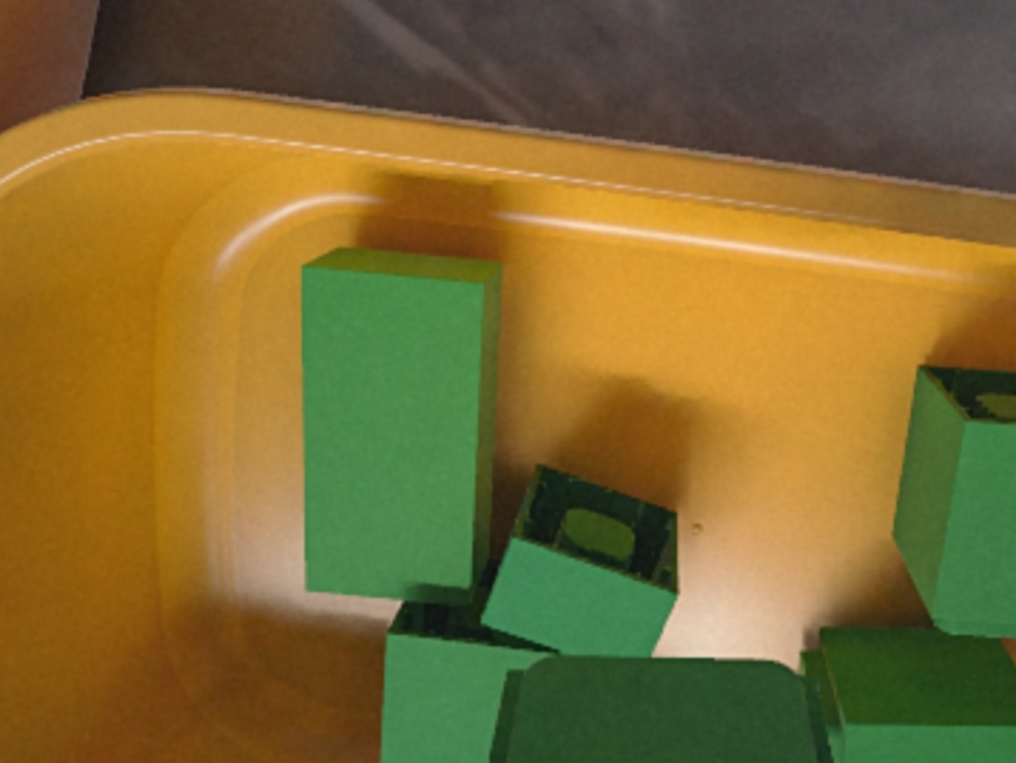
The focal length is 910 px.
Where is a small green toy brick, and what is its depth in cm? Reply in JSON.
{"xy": [564, 576], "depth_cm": 16.3}
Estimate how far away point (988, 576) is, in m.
0.162
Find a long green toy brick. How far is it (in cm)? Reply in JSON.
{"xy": [405, 488], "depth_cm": 16.9}
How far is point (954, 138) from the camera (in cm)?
17.4
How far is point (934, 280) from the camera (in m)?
0.179
